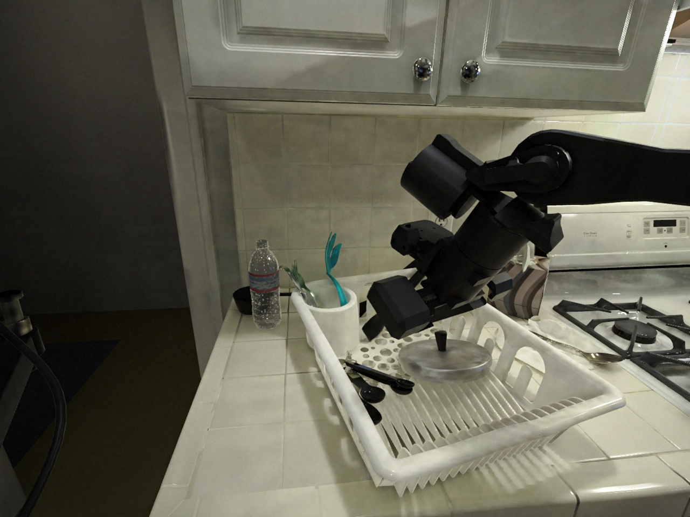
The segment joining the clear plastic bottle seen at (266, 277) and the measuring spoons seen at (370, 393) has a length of 0.315 meters.
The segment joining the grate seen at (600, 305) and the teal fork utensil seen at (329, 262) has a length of 0.727 meters.
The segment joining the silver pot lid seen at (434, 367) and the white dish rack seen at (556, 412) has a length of 0.169 meters.
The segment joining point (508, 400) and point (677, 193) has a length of 0.417 meters.
